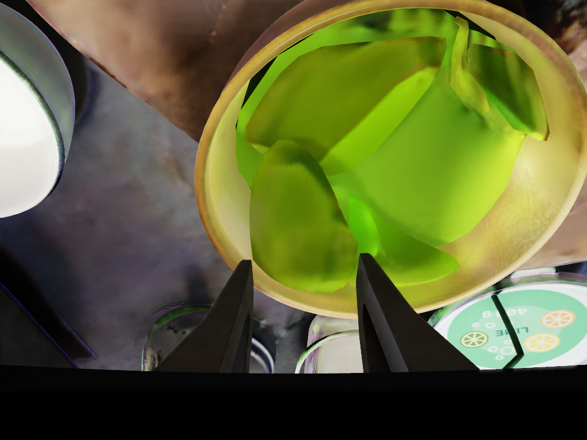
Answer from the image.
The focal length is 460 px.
Prompt: Quick check: how far is the thin dark green strip located at x=517, y=348 from the lettuce leaf located at x=289, y=251?
(A) 3.6 cm
(B) 5.9 cm
(C) 15.6 cm
(D) 9.6 cm
Response: (C) 15.6 cm

Prompt: Quick check: how far is the point at x=17, y=122 from the point at x=418, y=95?
(A) 5.0 cm
(B) 23.9 cm
(C) 10.9 cm
Response: (B) 23.9 cm

Prompt: Quick check: how far is the point at x=116, y=173 from the point at x=35, y=209?
(A) 10.0 cm
(B) 7.1 cm
Response: (B) 7.1 cm

Prompt: Quick check: how far is the point at x=539, y=152 from the point at x=10, y=295?
(A) 101.4 cm
(B) 35.5 cm
(C) 60.0 cm
Response: (B) 35.5 cm

Prompt: Quick one: depth of the point at x=199, y=346?
(A) 1.1 cm
(B) 2.3 cm
(C) 4.7 cm
(D) 9.9 cm
Response: (D) 9.9 cm

Prompt: Pick the nearer of the lettuce leaf located at x=289, y=251 and the thin dark green strip located at x=517, y=348.
(A) the thin dark green strip
(B) the lettuce leaf
Response: (B) the lettuce leaf

